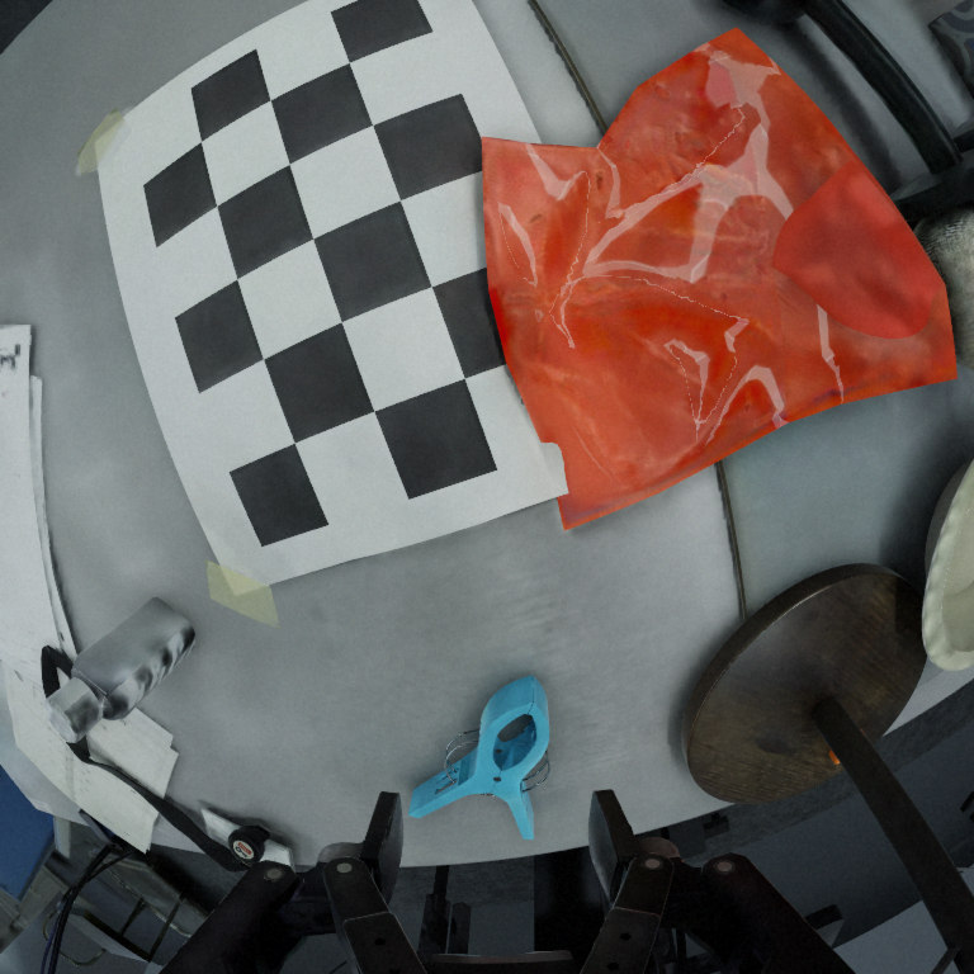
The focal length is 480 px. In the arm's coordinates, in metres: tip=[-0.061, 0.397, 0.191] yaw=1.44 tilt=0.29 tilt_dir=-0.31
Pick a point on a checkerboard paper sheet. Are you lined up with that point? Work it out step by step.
Checkerboard paper sheet: at (259, 301)
Spot straight below the gripper: (504, 659)
Offset right in the image: about -0.109 m
Offset up in the image: about 0.173 m
Image right, in the arm's axes = (cos(yaw), sin(yaw)) = (cos(1.44), sin(1.44)) = (0.130, 0.991)
Image up, in the arm's axes = (-sin(yaw), cos(yaw)) = (-0.991, 0.130)
Move = offset right * image right + offset up * image up = -0.109 * (0.130, 0.991) + 0.173 * (-0.991, 0.130) = (-0.186, -0.086) m
Target = tip + move = (-0.061, 0.397) + (-0.186, -0.086) = (-0.247, 0.311) m
Length of the move = sqrt((-0.186)^2 + (-0.086)^2) = 0.205 m
Lined up (within 0.02 m)? 0.205 >= 0.02, so no
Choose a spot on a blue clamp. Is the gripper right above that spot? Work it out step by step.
Blue clamp: at (499, 714)
Spot straight below the gripper: (504, 659)
Offset right in the image: about -0.003 m
Offset up in the image: about -0.018 m
Image right, in the arm's axes = (cos(yaw), sin(yaw)) = (cos(1.44), sin(1.44)) = (0.130, 0.991)
Image up, in the arm's axes = (-sin(yaw), cos(yaw)) = (-0.991, 0.130)
Move = offset right * image right + offset up * image up = -0.003 * (0.130, 0.991) + (-0.018) * (-0.991, 0.130) = (0.017, -0.005) m
Target = tip + move = (-0.061, 0.397) + (0.017, -0.005) = (-0.044, 0.392) m
Length of the move = sqrt(0.017^2 + (-0.005)^2) = 0.018 m
Lined up (within 0.02 m)? 0.018 < 0.02, so yes
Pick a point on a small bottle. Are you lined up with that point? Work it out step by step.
Small bottle: at (143, 665)
Spot straight below the gripper: (504, 659)
Offset right in the image: about -0.182 m
Offset up in the image: about 0.005 m
Image right, in the arm's axes = (cos(yaw), sin(yaw)) = (cos(1.44), sin(1.44)) = (0.130, 0.991)
Image up, in the arm's axes = (-sin(yaw), cos(yaw)) = (-0.991, 0.130)
Move = offset right * image right + offset up * image up = -0.182 * (0.130, 0.991) + 0.005 * (-0.991, 0.130) = (-0.029, -0.180) m
Target = tip + move = (-0.061, 0.397) + (-0.029, -0.180) = (-0.090, 0.217) m
Length of the move = sqrt((-0.029)^2 + (-0.180)^2) = 0.182 m
Lined up (within 0.02 m)? 0.182 >= 0.02, so no
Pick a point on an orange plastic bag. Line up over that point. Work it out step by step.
Orange plastic bag: at (789, 289)
Spot straight below the gripper: (504, 659)
Offset right in the image: about 0.114 m
Offset up in the image: about 0.178 m
Image right, in the arm's axes = (cos(yaw), sin(yaw)) = (cos(1.44), sin(1.44)) = (0.130, 0.991)
Image up, in the arm's axes = (-sin(yaw), cos(yaw)) = (-0.991, 0.130)
Move = offset right * image right + offset up * image up = 0.114 * (0.130, 0.991) + 0.178 * (-0.991, 0.130) = (-0.162, 0.136) m
Target = tip + move = (-0.061, 0.397) + (-0.162, 0.136) = (-0.223, 0.533) m
Length of the move = sqrt((-0.162)^2 + 0.136^2) = 0.212 m
Lined up already (within 0.02 m)? 0.212 >= 0.02, so no
